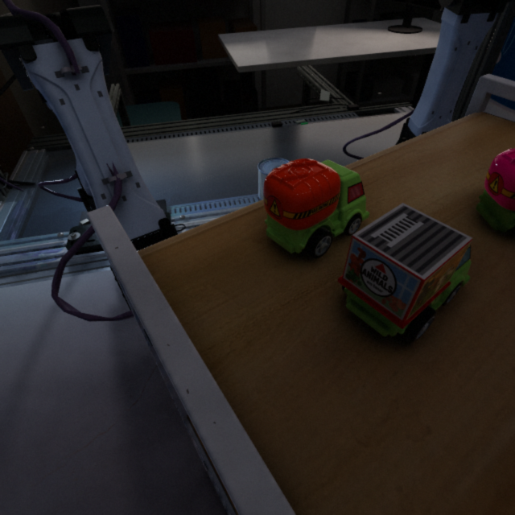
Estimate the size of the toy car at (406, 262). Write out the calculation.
Physical size ≈ 4.2 cm
Edge pixels: (362, 319), (439, 221)
Apparent size = √((439 - 362)² + (319 - 221)²) = 125 px
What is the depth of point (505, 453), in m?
0.097
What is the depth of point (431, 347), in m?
0.122
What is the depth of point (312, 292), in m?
0.141
